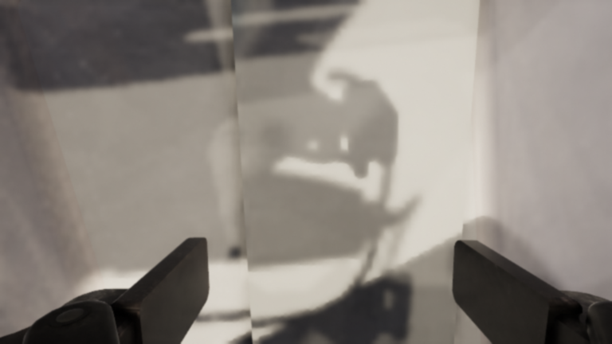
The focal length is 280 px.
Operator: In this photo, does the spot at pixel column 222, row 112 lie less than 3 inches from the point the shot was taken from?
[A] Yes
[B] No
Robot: [B]
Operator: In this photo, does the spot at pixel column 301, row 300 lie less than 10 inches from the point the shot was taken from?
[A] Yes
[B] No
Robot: [A]
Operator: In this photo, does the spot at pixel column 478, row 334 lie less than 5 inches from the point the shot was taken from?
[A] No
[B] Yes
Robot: [A]
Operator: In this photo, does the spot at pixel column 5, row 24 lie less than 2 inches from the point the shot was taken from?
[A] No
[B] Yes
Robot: [A]
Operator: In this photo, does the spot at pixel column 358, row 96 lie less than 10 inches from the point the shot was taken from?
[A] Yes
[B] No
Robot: [A]
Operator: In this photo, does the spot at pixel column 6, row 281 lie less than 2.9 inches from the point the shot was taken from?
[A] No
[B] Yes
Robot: [A]
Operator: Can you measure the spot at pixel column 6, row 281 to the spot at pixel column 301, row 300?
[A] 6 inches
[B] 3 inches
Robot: [A]
